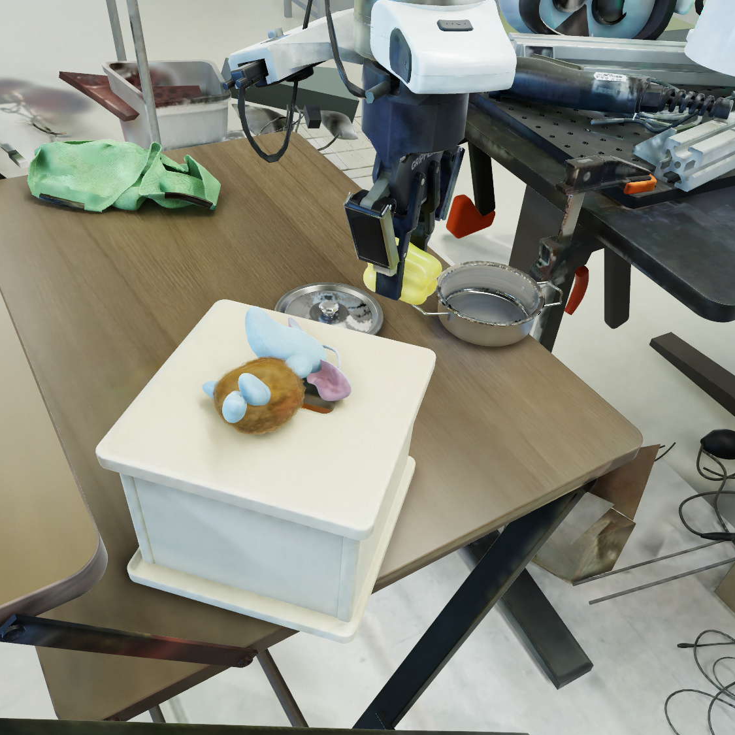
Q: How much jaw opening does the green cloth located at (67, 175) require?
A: 7.5 cm
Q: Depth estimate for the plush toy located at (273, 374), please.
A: 35.4 cm
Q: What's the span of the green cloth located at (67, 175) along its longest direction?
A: 18.6 cm
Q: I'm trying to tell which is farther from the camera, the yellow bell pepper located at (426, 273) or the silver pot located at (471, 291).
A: the silver pot
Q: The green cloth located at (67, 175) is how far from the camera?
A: 72.5 cm
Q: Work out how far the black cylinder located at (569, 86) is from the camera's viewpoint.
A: 74.6 cm
